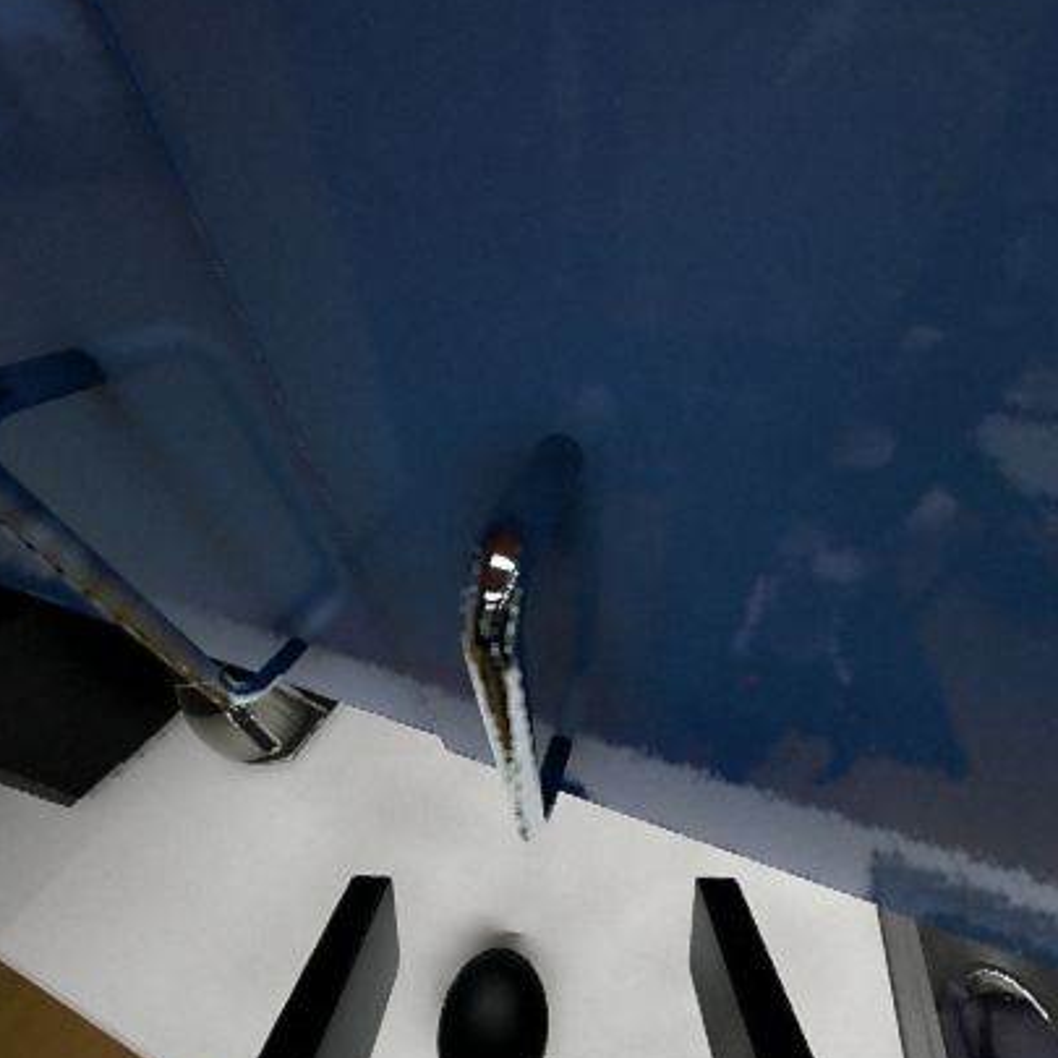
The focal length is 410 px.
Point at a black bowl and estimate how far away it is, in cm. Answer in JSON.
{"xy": [508, 1004], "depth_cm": 49.6}
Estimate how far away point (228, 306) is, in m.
0.066
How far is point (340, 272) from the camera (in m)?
0.052
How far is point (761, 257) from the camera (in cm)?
3.9
